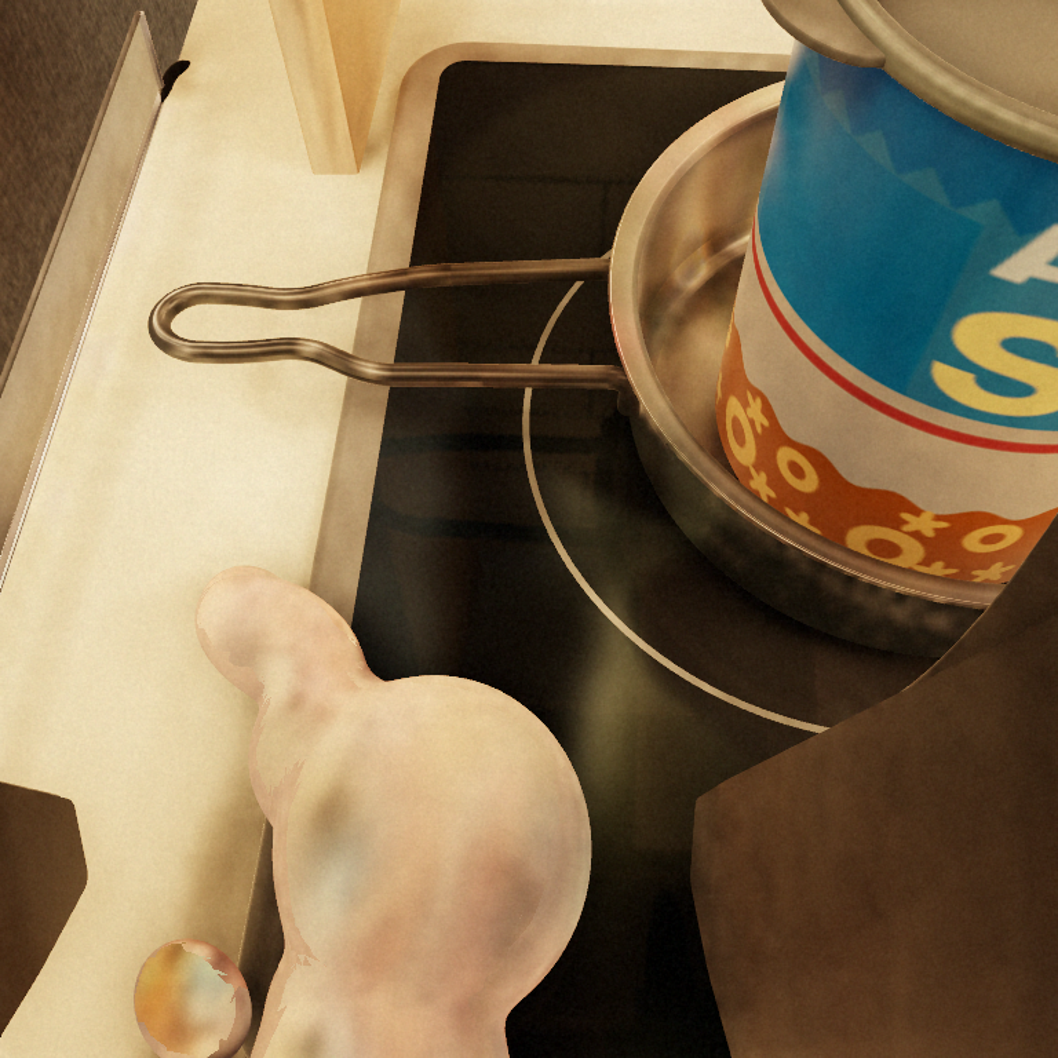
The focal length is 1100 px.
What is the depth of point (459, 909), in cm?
11.4
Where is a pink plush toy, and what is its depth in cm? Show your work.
Position in the image: (422, 938)
Endpoints: (271, 824), (579, 784)
Apparent size = √((579 − 271)² + (824 − 784)²) = 311 px
Real size ≈ 3.5 cm
Distance = focal length × real size / apparent size = 1100 × 3.5 / 311 = 12.4 cm
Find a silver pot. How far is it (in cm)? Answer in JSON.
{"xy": [663, 340], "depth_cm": 18.5}
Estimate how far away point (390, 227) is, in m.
0.20
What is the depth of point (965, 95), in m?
0.10
